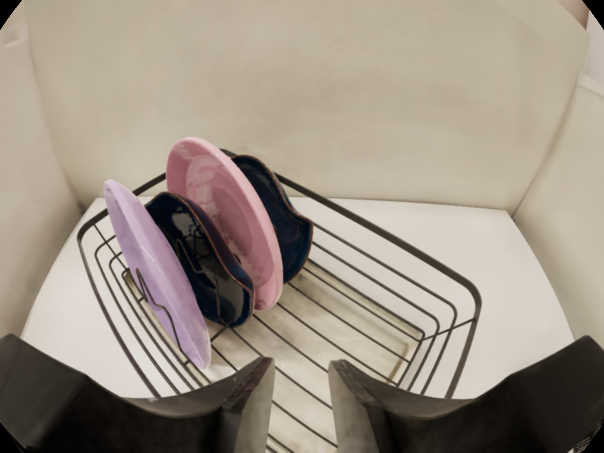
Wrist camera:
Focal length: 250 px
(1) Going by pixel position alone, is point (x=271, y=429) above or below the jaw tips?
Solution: below
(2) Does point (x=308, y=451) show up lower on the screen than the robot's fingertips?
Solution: yes
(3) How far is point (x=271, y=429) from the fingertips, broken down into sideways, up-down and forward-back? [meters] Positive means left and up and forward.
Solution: (+0.034, -0.193, +0.025)
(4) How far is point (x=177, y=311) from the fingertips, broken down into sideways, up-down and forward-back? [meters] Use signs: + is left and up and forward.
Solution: (+0.077, +0.002, +0.026)
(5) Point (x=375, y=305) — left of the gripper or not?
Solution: no
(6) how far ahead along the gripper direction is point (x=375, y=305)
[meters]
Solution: 0.151
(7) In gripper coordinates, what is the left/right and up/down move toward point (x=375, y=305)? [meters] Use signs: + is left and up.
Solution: (-0.093, -0.107)
